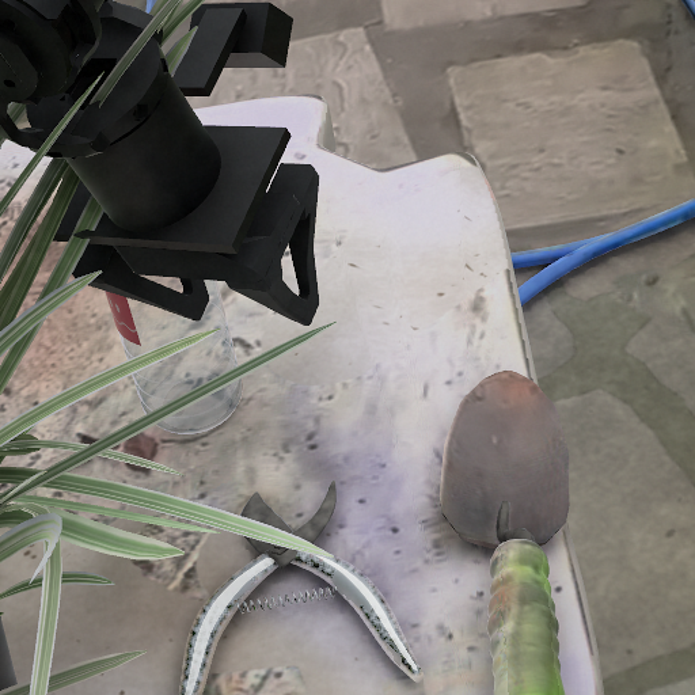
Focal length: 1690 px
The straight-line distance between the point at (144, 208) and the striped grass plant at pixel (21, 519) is 14.1 centimeters.
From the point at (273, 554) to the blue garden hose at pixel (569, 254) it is 119.2 centimeters.
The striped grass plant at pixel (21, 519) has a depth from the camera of 70.7 centimeters.
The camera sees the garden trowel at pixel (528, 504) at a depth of 94.2 centimeters.
